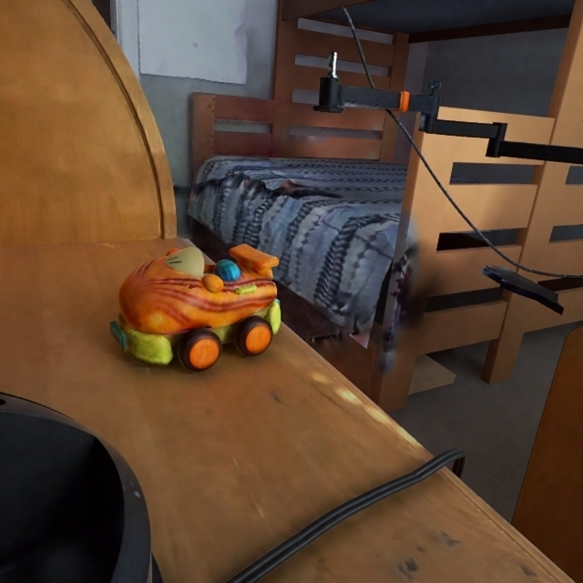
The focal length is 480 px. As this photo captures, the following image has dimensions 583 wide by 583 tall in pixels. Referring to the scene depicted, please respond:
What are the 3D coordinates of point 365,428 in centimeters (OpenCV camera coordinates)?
(4.3, 7.9, 27.8)

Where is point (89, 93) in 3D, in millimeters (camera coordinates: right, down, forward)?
(-216, -212, 518)

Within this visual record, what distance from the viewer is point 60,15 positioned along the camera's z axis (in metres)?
0.483

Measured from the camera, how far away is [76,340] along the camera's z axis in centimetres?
34.9

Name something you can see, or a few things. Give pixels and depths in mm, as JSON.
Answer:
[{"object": "orange toy car", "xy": [189, 302], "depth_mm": 311}]

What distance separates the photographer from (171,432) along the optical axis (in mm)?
261

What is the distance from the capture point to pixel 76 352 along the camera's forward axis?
1.089ft

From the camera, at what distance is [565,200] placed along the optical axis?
5.317 feet

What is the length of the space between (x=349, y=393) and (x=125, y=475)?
7.10 inches

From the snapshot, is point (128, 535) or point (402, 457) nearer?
point (128, 535)

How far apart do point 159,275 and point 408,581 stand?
227 mm

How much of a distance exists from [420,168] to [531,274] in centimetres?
68.2

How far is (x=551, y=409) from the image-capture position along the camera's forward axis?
365 millimetres

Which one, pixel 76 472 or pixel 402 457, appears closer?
pixel 76 472

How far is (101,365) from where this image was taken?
319mm

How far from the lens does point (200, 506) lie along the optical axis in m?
0.215

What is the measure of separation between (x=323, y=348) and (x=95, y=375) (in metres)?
1.478

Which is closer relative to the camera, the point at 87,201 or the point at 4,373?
the point at 4,373
